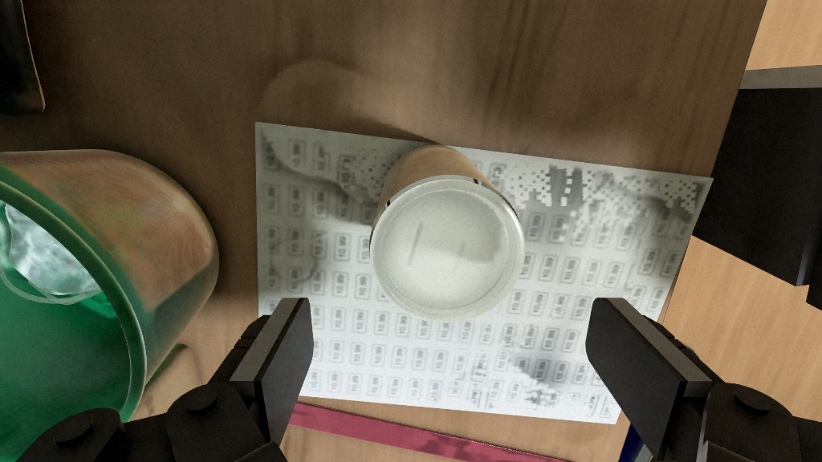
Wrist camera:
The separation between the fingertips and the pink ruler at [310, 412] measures 24.5 cm.
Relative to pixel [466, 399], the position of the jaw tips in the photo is higher.
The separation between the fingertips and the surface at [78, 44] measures 26.4 cm.
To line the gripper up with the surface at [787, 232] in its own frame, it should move 26.7 cm to the right and 2.9 cm down.
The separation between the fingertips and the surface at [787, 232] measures 31.0 cm.
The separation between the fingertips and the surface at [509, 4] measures 18.5 cm.
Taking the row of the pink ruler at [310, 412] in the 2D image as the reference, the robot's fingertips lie above it.
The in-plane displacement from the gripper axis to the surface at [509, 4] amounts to 4.3 cm to the right and 11.5 cm up.
